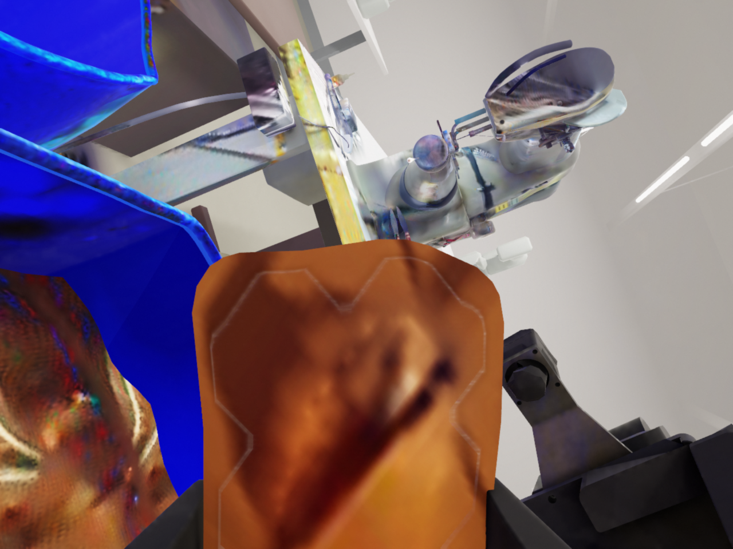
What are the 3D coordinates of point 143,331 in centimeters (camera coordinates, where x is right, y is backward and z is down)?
(-19.0, -49.3, 4.9)

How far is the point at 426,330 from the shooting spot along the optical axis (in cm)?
9.0

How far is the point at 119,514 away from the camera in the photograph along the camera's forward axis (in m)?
0.438

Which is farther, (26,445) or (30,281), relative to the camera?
(30,281)

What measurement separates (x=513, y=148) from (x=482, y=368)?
1092 mm

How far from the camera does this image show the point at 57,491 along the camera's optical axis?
391mm

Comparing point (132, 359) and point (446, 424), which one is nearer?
point (446, 424)

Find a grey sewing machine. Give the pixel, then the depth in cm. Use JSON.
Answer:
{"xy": [536, 118], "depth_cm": 85.1}

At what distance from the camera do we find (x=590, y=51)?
0.840 m

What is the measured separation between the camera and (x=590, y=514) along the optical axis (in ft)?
0.837

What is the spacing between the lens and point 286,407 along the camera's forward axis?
0.290ft

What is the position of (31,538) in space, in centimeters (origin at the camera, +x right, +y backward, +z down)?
(-21.1, -36.6, 16.7)

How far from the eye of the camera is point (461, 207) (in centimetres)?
115.7

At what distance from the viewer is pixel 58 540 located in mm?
382

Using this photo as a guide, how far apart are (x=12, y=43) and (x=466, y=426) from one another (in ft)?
1.106

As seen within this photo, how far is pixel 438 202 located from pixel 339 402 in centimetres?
100.1

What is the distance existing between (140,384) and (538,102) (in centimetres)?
66.7
